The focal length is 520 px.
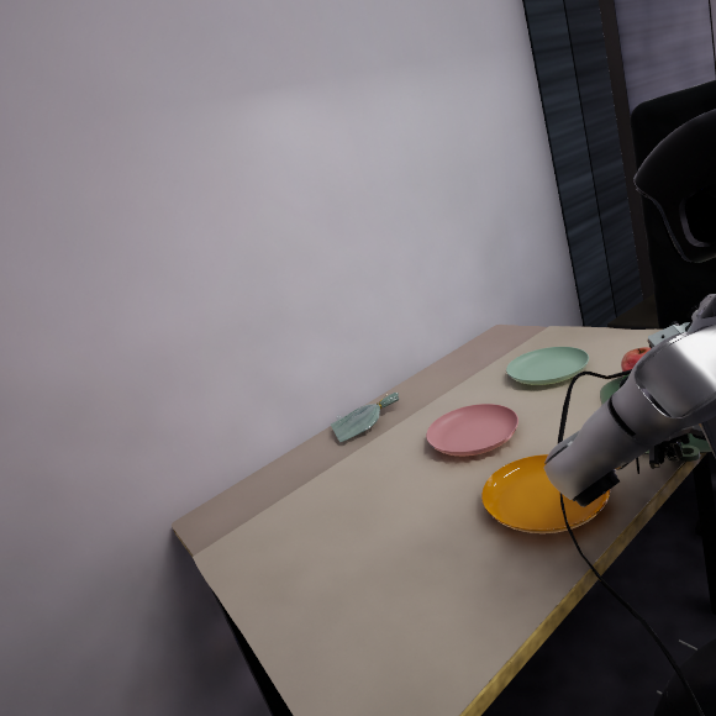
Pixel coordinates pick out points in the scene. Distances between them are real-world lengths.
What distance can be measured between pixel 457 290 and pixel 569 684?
3.612 feet

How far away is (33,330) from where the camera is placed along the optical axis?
958mm

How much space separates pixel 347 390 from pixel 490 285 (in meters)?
0.626

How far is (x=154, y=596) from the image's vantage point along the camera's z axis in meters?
1.135

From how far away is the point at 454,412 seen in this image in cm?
116.4

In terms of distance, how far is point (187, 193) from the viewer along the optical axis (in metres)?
1.093

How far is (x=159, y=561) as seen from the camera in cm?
113.4

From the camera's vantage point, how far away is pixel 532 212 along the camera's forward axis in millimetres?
1759

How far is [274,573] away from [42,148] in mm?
863

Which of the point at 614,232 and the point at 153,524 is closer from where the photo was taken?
the point at 153,524

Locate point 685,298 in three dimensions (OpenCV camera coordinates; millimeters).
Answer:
(850, -156, 1349)

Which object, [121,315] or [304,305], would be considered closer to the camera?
[121,315]

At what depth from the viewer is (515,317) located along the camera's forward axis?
175.3cm

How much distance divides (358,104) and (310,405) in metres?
0.782

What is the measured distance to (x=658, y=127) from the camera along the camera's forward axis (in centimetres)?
122.6

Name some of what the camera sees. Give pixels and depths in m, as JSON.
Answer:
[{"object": "light green plate", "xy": [551, 368], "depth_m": 1.260}, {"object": "pink plate", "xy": [452, 430], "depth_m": 1.128}]

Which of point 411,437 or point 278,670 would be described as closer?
point 278,670

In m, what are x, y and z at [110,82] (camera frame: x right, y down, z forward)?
(-0.480, -0.535, 0.990)
